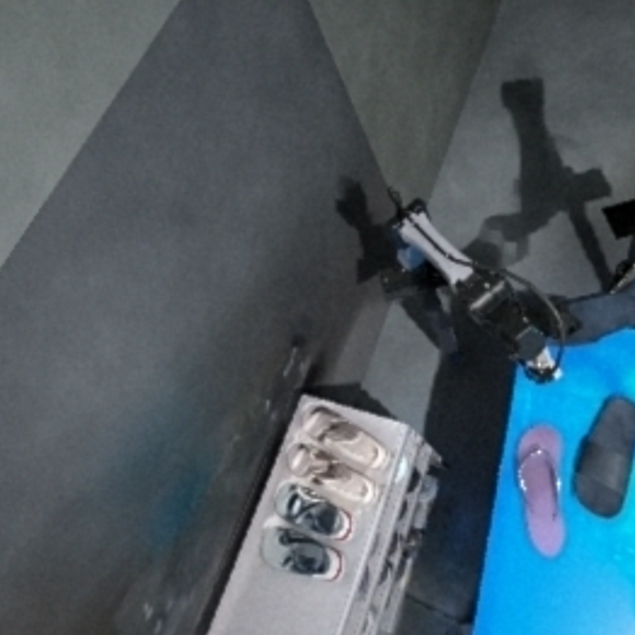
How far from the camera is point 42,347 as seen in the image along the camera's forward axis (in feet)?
3.116

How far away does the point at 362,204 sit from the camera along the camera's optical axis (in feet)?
6.263

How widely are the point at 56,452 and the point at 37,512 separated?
0.350 ft

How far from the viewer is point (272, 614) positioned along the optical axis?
58.84 inches

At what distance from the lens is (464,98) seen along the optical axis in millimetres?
2633

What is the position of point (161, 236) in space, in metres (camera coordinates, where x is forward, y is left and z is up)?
(1.106, 0.318, 0.184)

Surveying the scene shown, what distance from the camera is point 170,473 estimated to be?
4.537ft

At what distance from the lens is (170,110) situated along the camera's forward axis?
101.8 centimetres

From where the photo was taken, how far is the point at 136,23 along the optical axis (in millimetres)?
886

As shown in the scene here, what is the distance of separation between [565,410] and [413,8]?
4.687 ft

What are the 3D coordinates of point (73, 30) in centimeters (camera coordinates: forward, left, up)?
(79.4, 38.5, 46.1)

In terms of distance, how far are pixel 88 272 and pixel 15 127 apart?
28.6 centimetres

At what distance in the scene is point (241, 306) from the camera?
143.3cm
